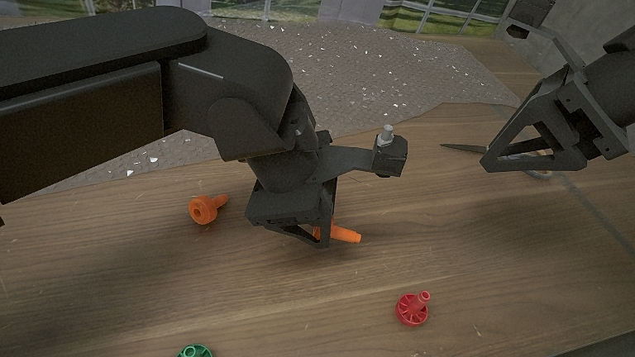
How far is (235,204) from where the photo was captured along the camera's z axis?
1.500ft

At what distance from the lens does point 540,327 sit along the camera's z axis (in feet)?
1.369

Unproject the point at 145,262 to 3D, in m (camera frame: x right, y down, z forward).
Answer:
(-0.188, 0.091, 0.385)

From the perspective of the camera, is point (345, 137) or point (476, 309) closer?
point (476, 309)

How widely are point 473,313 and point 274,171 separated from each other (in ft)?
0.987

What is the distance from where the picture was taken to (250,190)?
477 mm

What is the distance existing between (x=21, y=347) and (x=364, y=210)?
0.386 meters

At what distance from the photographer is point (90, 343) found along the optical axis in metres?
0.326

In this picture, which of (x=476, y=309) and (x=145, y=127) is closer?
(x=145, y=127)

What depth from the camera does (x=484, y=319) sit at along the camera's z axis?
41.2cm

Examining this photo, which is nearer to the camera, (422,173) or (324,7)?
(422,173)

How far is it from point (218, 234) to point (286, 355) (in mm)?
158

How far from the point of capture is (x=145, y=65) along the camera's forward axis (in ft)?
0.695

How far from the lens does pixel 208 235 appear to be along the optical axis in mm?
420

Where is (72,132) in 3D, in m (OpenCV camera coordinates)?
(-0.137, -0.026, 0.198)

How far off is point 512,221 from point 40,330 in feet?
1.920

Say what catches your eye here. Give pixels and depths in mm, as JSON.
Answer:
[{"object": "scissors", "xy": [452, 145], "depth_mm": 614}, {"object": "red toy", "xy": [412, 310], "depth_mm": 380}, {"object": "orange toy", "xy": [344, 234], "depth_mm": 377}]

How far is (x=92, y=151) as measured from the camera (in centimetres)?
21.7
